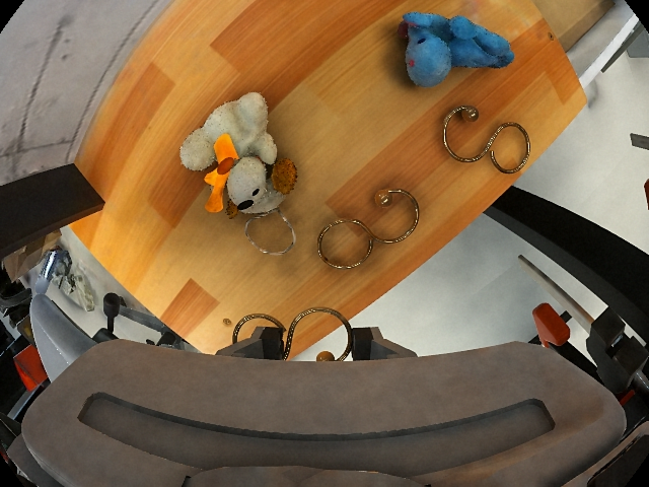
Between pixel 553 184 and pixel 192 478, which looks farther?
pixel 553 184

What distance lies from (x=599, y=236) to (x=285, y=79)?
1.377ft

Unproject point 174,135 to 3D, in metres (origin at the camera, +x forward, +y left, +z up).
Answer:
(0.139, 0.094, 0.068)

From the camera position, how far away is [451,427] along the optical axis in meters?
0.056

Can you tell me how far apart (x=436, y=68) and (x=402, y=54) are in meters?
0.034

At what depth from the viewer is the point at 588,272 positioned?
0.225m

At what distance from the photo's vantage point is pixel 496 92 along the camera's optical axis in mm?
126

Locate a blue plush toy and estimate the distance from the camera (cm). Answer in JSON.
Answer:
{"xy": [461, 38], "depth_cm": 8.3}

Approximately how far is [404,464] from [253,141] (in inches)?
5.39

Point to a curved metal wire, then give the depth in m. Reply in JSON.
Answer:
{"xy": [386, 196], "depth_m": 0.145}

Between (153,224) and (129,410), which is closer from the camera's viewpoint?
(129,410)

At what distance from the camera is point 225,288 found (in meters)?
0.182

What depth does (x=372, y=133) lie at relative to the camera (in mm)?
141

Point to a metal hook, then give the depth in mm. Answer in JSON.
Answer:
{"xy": [323, 355], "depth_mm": 135}

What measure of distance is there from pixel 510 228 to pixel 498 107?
409 millimetres

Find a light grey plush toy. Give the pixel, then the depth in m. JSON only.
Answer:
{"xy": [245, 147], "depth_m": 0.120}

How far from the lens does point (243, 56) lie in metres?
0.122

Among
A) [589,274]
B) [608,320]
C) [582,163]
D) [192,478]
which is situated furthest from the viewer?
[582,163]

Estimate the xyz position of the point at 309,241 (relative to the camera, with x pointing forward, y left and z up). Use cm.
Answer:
(16.7, 0.9, 0.1)

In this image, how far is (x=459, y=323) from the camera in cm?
93.5

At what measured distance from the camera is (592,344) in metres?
0.114
